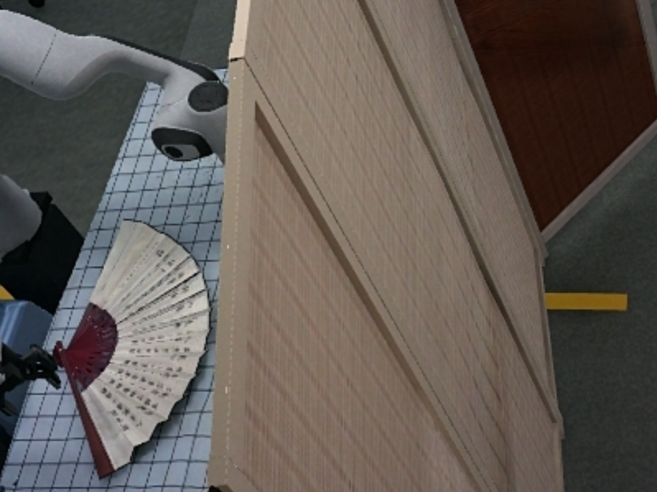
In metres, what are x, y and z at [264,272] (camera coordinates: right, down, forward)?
(-0.060, 0.025, 1.189)

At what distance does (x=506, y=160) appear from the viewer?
9.111 ft

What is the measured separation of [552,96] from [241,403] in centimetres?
190.9

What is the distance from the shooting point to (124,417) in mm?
2247

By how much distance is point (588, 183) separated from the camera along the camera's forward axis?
3.051m

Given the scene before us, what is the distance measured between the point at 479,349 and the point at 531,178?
843 millimetres

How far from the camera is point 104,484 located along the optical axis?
2201mm

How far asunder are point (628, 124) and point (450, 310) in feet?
4.158

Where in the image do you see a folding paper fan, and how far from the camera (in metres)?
(114, 408), 2.264 metres

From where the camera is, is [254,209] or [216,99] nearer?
[254,209]

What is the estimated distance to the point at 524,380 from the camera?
248.4 cm

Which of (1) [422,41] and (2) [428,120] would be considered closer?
(2) [428,120]

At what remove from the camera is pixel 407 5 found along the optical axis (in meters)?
2.087

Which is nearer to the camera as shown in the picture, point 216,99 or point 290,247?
point 290,247

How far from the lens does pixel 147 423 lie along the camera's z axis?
220.9 cm

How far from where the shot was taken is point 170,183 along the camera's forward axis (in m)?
2.584

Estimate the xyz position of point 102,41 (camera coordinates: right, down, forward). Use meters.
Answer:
(-0.380, -0.345, 2.144)

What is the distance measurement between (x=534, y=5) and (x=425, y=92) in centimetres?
62.4
